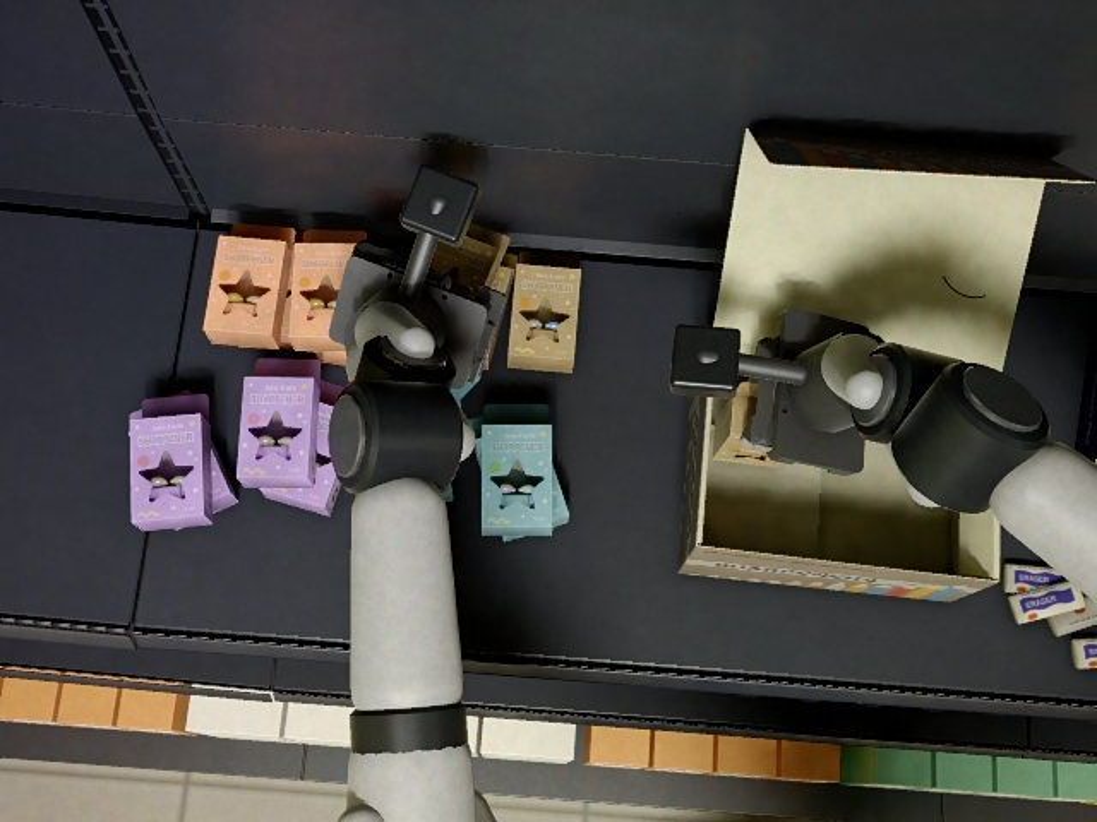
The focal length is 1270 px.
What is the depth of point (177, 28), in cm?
78.9
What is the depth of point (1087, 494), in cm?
63.8
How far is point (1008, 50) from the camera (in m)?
0.748
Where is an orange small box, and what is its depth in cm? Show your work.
Position in the image: (252, 283)
Edge pixels: (211, 279), (287, 291)
Apparent size = sqrt((287 - 211)^2 + (291 - 279)^2) = 77 px
Real size ≈ 5.7 cm
Depth = focal length * real size / apparent size = 1270 * 5.7 / 77 = 94.0 cm
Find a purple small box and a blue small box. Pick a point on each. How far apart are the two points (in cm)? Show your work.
Purple small box: at (271, 446), depth ≈ 92.2 cm
Blue small box: at (503, 504), depth ≈ 91.8 cm
Difference across the image ≈ 17.3 cm
Depth difference = 92.2 - 91.8 = 0.4 cm
Total distance = sqrt(difference across the image^2 + depth difference^2) = sqrt(17.3^2 + 0.4^2) = 17.3 cm
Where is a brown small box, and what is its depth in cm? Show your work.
Position in the image: (532, 343)
Edge pixels: (512, 308), (577, 314)
Apparent size = sqrt((577 - 512)^2 + (314 - 308)^2) = 65 px
Real size ≈ 5.1 cm
Depth = focal length * real size / apparent size = 1270 * 5.1 / 65 = 99.6 cm
